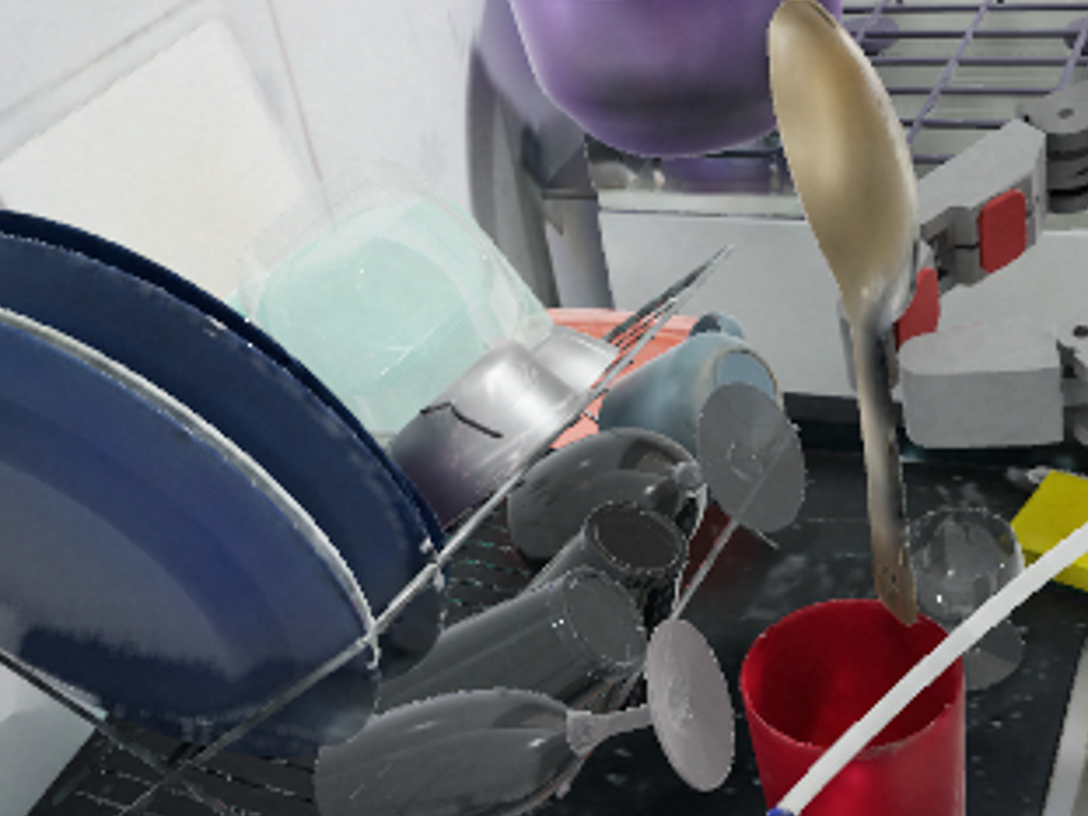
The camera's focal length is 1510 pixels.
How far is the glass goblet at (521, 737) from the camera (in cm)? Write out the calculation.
Actual size ≈ 17.1 cm
Edge pixels: (314, 777), (730, 697)
Apparent size = √((730 - 314)² + (777 - 697)²) = 424 px
Depth = focal length × actual size / apparent size = 1510 × 17.1 / 424 = 60.9 cm
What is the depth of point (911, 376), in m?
0.487
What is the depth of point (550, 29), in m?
1.215
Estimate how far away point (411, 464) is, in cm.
63.0
